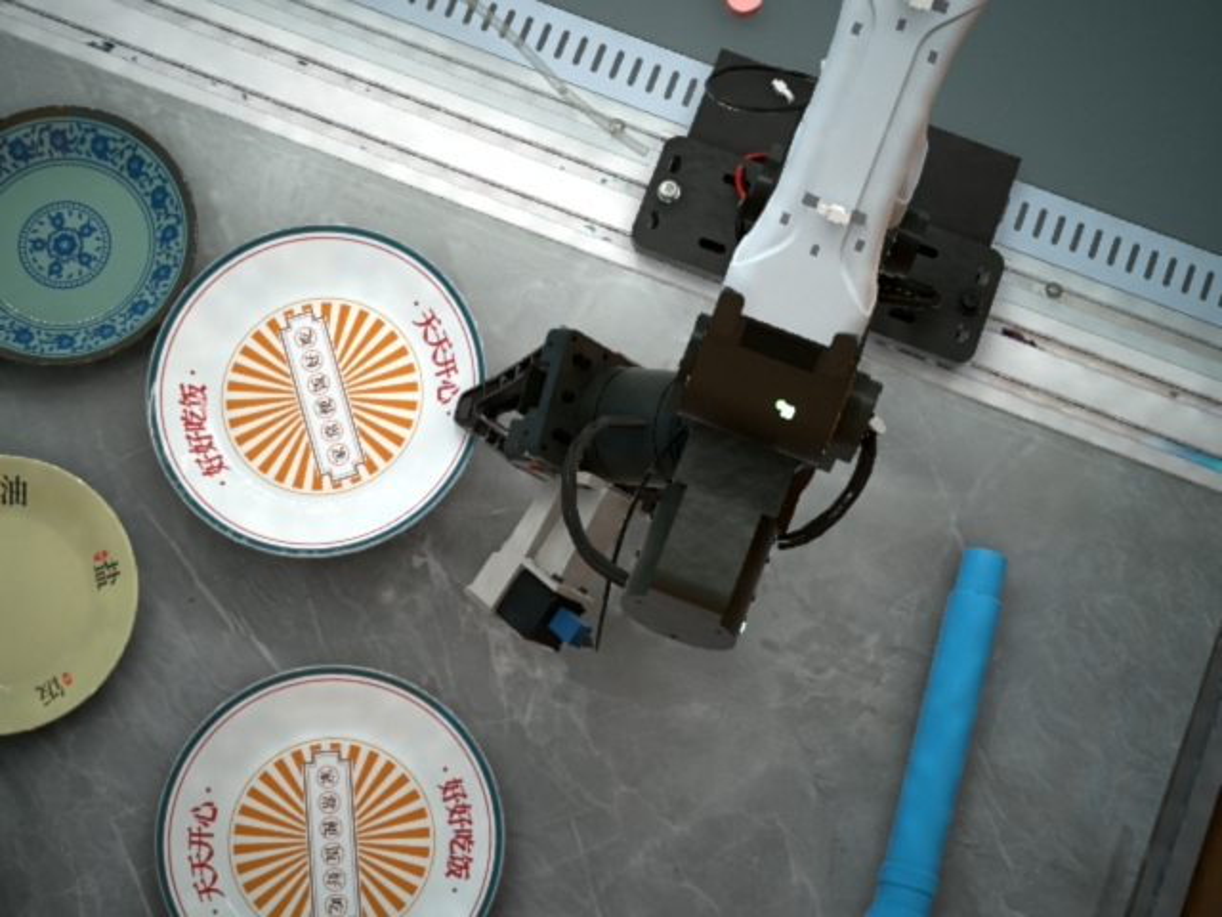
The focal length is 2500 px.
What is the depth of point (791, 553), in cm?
134.6
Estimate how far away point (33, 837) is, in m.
1.291
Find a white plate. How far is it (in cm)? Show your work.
Location: (350, 447)
Edge pixels: (286, 555), (344, 223)
Size in the image = √((344 − 286)² + (555 − 223)²) = 337 px
Actual size ≈ 17.7 cm
Distance = focal length × actual size / size in the image = 2500 × 17.7 / 337 = 131.3 cm
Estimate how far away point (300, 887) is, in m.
1.285
